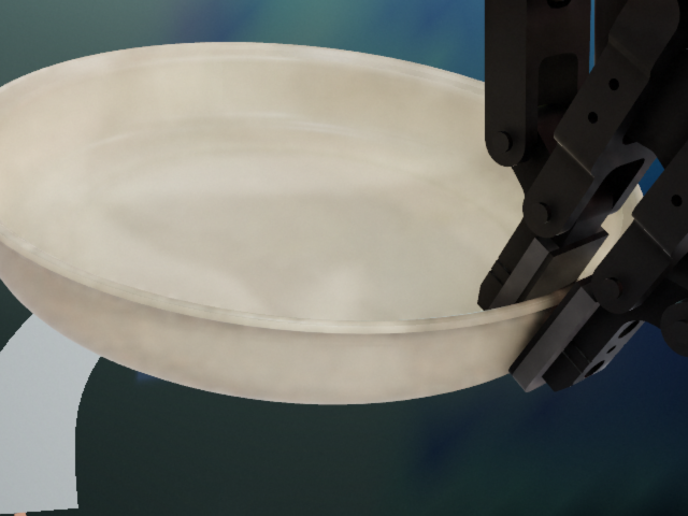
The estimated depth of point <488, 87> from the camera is 27.1cm.
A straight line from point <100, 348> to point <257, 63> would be 17.1cm long.
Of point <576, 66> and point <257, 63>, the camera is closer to point <576, 66>.
